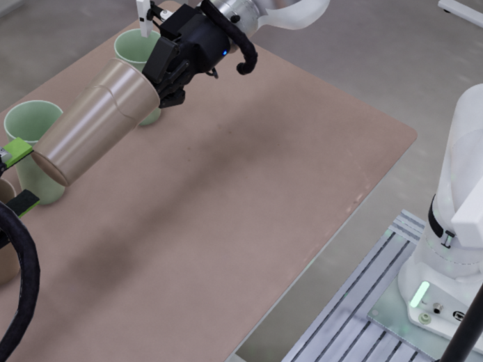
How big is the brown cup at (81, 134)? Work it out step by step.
Real size ~ 17.3 cm
Edge pixels: (44, 172), (142, 74)
Size in the image = sqrt((142 - 44)**2 + (172 - 74)**2) = 139 px
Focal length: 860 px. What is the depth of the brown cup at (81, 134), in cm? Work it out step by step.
Distance = focal length * real size / size in the image = 860 * 17.3 / 139 = 107.0 cm
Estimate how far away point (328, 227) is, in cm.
139.8
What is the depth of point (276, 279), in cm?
131.5
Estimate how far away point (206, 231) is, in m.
1.367
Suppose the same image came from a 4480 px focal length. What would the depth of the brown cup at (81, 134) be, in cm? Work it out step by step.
Distance = focal length * real size / size in the image = 4480 * 17.3 / 139 = 557.6 cm
